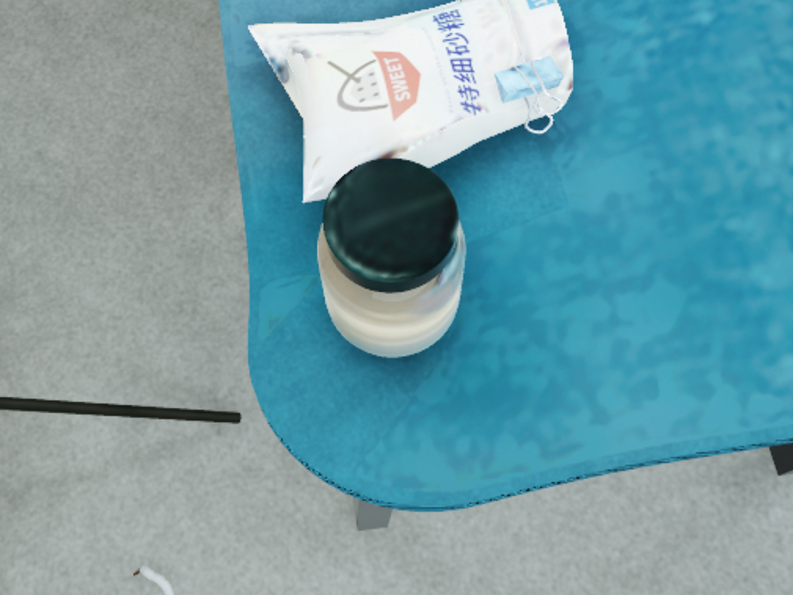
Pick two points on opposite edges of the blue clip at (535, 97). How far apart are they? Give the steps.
Actual size ~ 3.8 cm
Opposite edges: (524, 64), (546, 130)
Size in pixels = sqrt((546 - 524)**2 + (130 - 64)**2) = 70 px
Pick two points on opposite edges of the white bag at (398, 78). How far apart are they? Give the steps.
Actual size ~ 15.8 cm
Opposite edges: (297, 109), (565, 28)
Size in pixels = sqrt((565 - 297)**2 + (109 - 28)**2) = 280 px
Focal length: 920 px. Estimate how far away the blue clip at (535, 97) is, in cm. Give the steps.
Depth = focal length * actual size / size in pixels = 920 * 3.8 / 70 = 49.9 cm
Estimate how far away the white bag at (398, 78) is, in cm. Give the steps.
Depth = focal length * actual size / size in pixels = 920 * 15.8 / 280 = 51.9 cm
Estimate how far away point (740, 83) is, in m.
0.539
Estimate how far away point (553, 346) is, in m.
0.492
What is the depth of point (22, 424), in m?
1.274
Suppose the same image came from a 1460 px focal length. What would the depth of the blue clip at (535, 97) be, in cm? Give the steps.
Depth = focal length * actual size / size in pixels = 1460 * 3.8 / 70 = 79.3 cm
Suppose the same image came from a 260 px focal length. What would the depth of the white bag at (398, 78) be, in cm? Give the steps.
Depth = focal length * actual size / size in pixels = 260 * 15.8 / 280 = 14.7 cm
